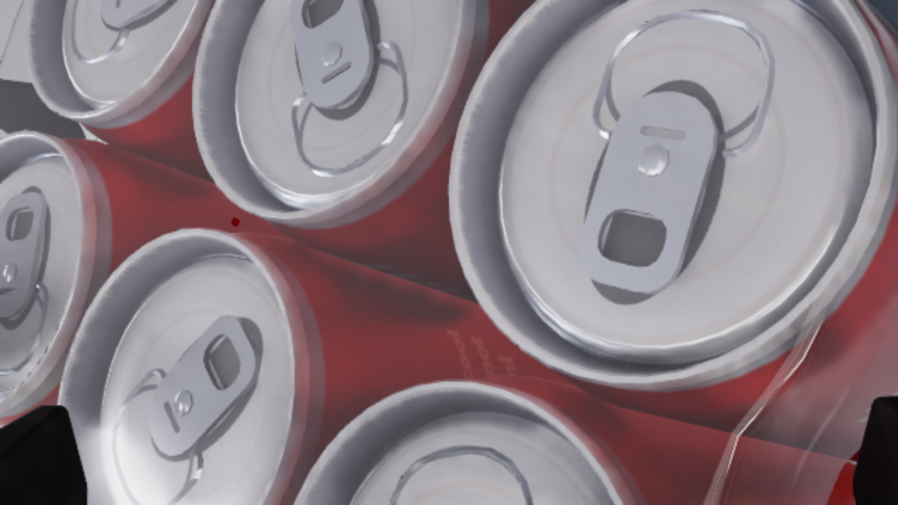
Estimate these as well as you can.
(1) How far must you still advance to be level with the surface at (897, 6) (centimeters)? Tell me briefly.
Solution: About 16.0cm along the axis.
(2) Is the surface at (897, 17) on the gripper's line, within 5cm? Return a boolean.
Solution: False
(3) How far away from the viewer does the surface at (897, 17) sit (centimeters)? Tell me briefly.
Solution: Estimated at 25.5cm.
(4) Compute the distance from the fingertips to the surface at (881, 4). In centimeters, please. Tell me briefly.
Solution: Close to 19.5cm.
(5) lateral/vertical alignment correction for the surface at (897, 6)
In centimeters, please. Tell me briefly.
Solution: 11.0cm to the right and 0.0cm up, roughly.
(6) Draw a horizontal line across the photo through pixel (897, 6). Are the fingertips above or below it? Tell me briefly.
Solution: The fingertips appear below pixel (897, 6) in the photo.
